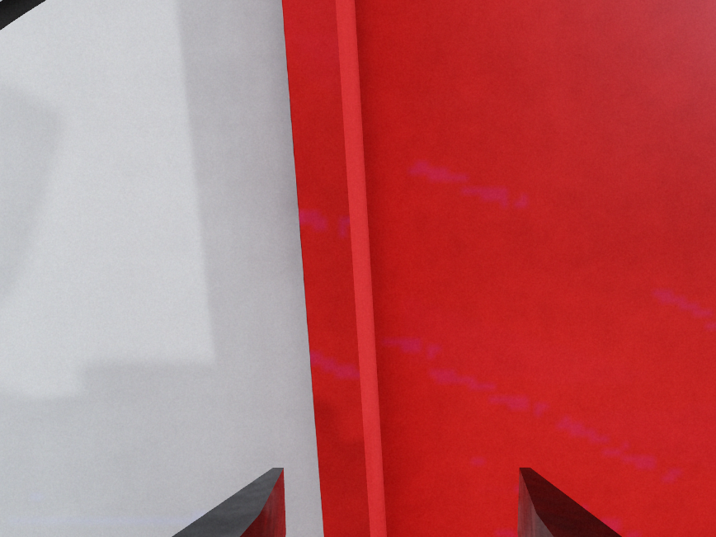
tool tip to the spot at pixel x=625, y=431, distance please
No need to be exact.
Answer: The gap is 7 cm.
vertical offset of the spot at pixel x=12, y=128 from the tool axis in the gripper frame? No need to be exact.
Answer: It's 5 cm up in the gripper's frame.
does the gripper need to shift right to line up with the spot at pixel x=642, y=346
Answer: yep
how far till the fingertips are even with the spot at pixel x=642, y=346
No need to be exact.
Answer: About 6 cm.
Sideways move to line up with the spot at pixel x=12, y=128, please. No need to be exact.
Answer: Close to 8 cm to the left.
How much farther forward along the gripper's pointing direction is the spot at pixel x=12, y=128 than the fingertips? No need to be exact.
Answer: Still 6 cm.
